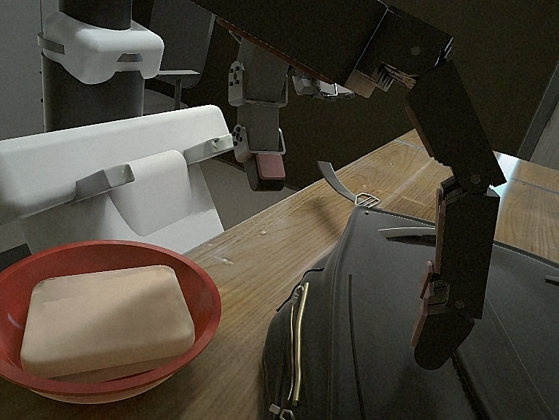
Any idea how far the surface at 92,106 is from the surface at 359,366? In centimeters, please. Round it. roughly 64 cm
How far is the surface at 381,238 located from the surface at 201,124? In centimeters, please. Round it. My estimate is 59 cm.
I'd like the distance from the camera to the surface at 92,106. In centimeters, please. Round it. The surface at 92,106 sits about 74 cm away.
